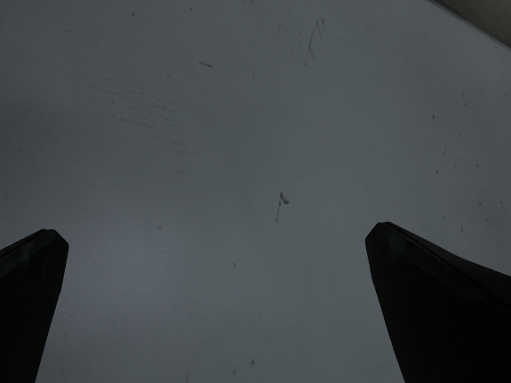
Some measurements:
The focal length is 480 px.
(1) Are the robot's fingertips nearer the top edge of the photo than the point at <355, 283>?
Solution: Yes.
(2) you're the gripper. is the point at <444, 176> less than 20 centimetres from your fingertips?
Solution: No.
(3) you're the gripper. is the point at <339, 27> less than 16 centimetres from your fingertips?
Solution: No.
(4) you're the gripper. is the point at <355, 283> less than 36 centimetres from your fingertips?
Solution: Yes.
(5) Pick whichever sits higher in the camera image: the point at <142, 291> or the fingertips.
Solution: The fingertips.
